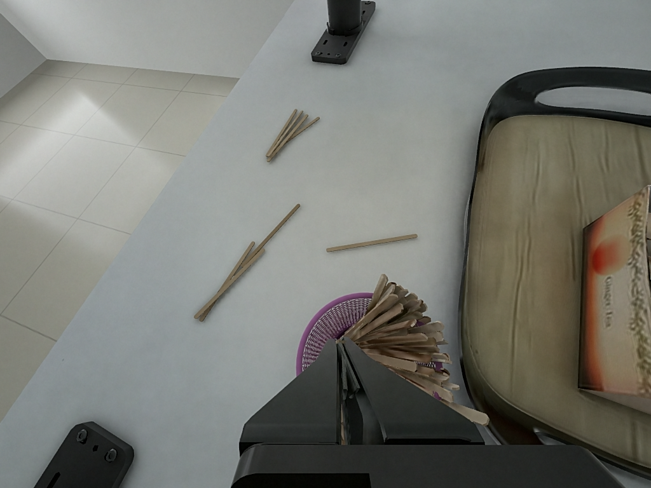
I'm trying to figure out if the purple mesh cup located at column 351, row 297 or the spot at column 126, row 292 is closer to the camera. Which?
[1] the spot at column 126, row 292
[2] the purple mesh cup located at column 351, row 297
[2]
What is the distance between the camera and the flat wooden stick located at column 400, row 363?
[1] 6.7 in
[2] 3.2 in
[1]
distance from camera to the spot at column 495, row 351?
[1] 9.3 in
[2] 6.1 in
[1]
Depth reading at the spot at column 107, row 253?
[1] 55.4 in
[2] 82.1 in
[1]
Is the spot at column 219, row 274 less than 20 in from the camera?
[1] Yes
[2] No
[1]
The spot at column 293, row 301 — depth?
[1] 19.3 in
[2] 33.2 in
[3] 57.2 in
[4] 11.2 in
[4]
Can you tell how far the spot at column 338, row 337 is from the camera?
[1] 7.0 in
[2] 14.8 in
[3] 4.9 in
[4] 10.2 in
[4]
how far the purple mesh cup located at column 351, row 297 from the flat wooden stick located at column 400, row 363
[1] 2.1 in
[2] 1.3 in
[1]
